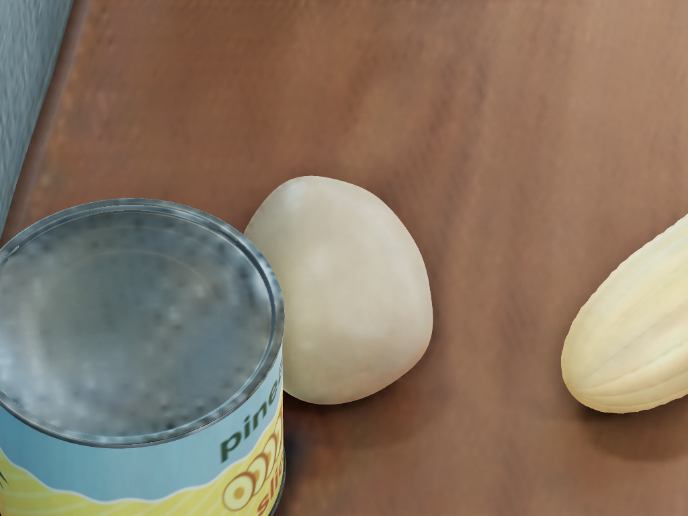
Question: For this image, determine the depth of the spot at pixel (27, 261). Use millimeters.
Answer: 543 millimeters

Question: For this image, determine the depth of the spot at pixel (148, 479). Use millimeters.
Answer: 521 millimeters

Question: For this image, determine the depth of the spot at pixel (355, 280). Use millimeters.
Answer: 565 millimeters

Question: For this image, determine the depth of the spot at pixel (631, 166). Use millimeters.
Answer: 633 millimeters

Question: For this image, determine the depth of the spot at pixel (505, 250). Use millimeters.
Answer: 615 millimeters

Question: For this image, determine the depth of the spot at pixel (354, 3). Use millimeters.
Answer: 669 millimeters

Question: For this image, is the spot at pixel (200, 143) less than 300 millimeters away from the camera? (Y/N)
Answer: N

Question: Please compute the straight-line distance between the spot at pixel (505, 250) and the spot at pixel (631, 166). Use millimeters.
Answer: 42 millimeters

